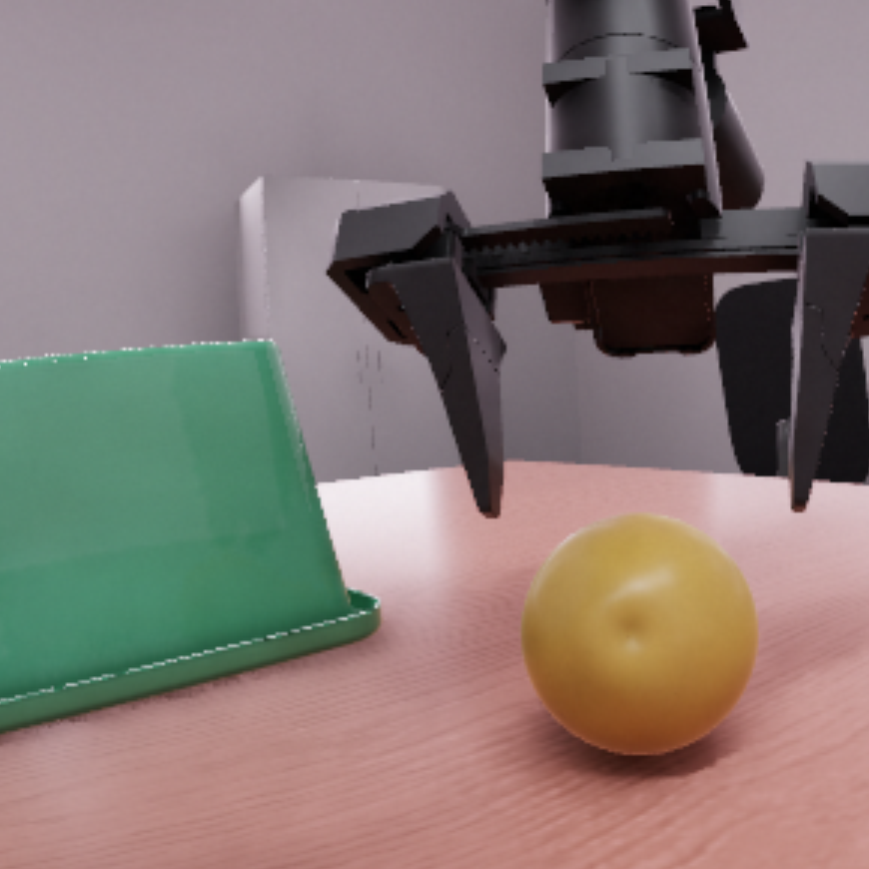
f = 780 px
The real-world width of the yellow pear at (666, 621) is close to 2.3 inches.
